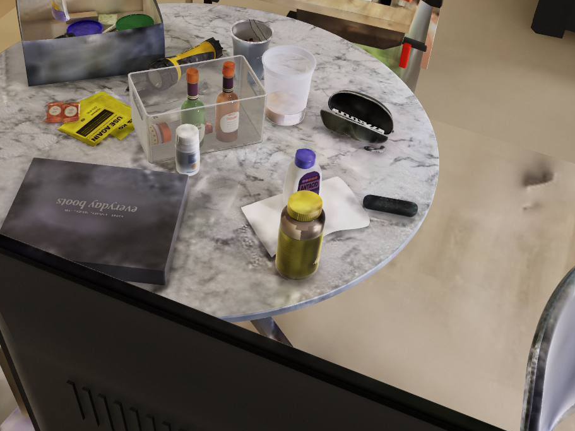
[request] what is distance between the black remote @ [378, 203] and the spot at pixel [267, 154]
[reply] ~0.27 metres
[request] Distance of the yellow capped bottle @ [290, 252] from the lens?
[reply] ~1.48 metres
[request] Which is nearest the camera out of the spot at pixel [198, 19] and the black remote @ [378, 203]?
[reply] the black remote @ [378, 203]
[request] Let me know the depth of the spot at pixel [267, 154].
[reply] ~1.78 metres
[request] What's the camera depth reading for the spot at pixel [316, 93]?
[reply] ~1.96 metres
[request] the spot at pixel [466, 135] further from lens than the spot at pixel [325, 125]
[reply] yes
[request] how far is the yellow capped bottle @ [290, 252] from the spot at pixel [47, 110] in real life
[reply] ~0.69 metres
